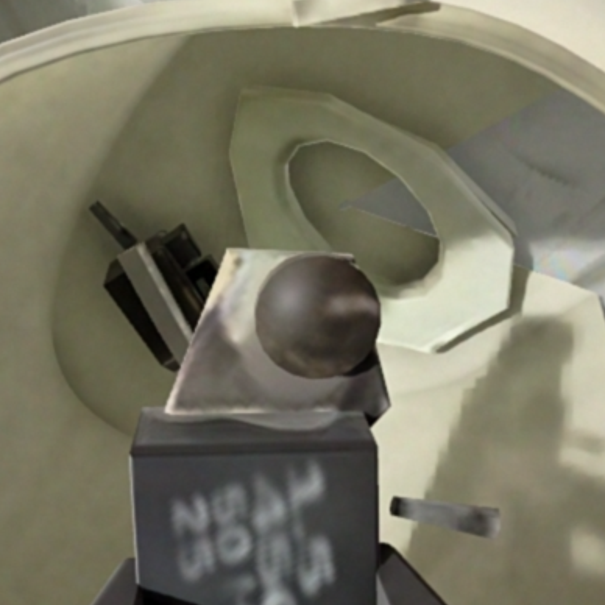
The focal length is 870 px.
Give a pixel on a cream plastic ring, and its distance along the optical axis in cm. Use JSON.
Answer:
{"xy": [454, 211], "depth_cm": 23.6}

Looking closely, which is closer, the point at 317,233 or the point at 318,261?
the point at 318,261

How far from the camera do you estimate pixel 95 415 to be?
26.5cm

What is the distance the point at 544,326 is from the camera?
10.57 inches

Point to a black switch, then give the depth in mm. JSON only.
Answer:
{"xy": [164, 272], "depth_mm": 233}

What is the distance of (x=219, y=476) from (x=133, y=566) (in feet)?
0.056

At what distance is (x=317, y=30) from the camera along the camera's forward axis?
0.244 metres

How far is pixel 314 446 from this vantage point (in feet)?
0.311

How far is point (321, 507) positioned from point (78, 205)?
0.169 meters

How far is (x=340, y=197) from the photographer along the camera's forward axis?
0.851ft

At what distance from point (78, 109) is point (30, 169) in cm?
1.6

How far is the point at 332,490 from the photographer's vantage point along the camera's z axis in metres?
0.095

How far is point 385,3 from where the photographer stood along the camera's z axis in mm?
81

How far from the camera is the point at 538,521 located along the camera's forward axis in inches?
8.00

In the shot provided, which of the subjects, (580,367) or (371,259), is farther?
(371,259)

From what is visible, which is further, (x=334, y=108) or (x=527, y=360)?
(x=527, y=360)

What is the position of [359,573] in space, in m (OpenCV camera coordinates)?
(0.006, 0.030, 0.097)

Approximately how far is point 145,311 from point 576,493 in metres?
0.118

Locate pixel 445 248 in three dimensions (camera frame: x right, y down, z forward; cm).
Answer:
(4.0, -1.5, 24.3)
